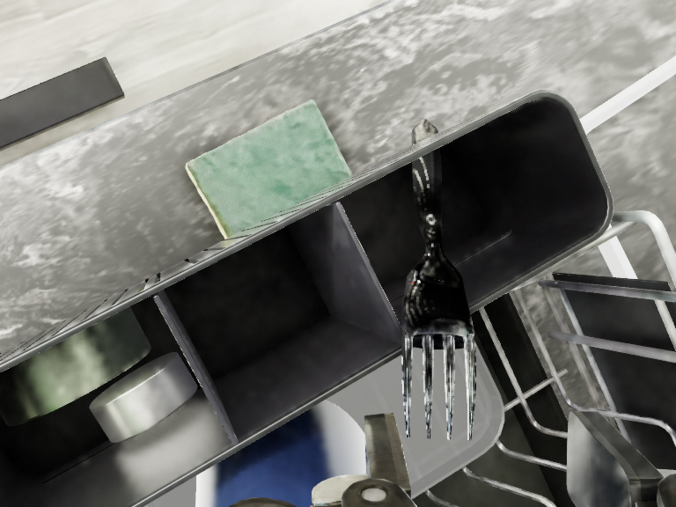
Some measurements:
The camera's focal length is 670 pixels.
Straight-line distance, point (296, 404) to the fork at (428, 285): six centimetres.
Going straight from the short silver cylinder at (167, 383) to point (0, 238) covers fourteen centimetres.
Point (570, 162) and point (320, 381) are thirteen centimetres apart.
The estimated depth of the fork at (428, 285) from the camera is twenty-four centimetres.
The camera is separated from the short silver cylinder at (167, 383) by twenty-seven centimetres.
